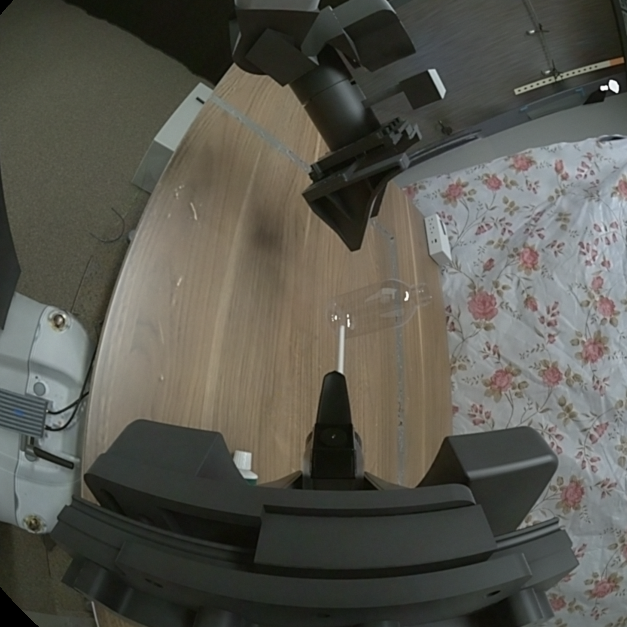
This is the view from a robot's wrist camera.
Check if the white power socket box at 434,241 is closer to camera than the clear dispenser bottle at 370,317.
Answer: No.
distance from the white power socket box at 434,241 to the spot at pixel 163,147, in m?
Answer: 0.959 meters.
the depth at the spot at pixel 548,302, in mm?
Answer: 578 millimeters.
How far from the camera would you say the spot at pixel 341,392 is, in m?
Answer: 0.137 meters.
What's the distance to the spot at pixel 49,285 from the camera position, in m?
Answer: 0.756 meters.
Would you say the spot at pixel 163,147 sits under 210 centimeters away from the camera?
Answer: Yes.
